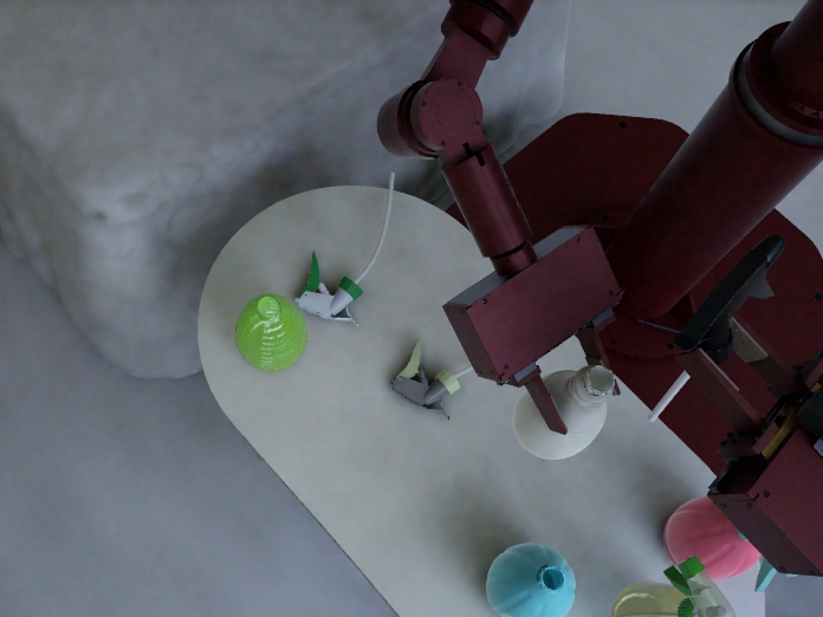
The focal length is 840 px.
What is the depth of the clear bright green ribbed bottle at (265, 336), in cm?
98.8
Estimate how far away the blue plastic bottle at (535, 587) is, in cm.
90.6
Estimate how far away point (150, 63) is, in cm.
115.2
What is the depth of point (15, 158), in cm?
117.1
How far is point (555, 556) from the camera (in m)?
0.864
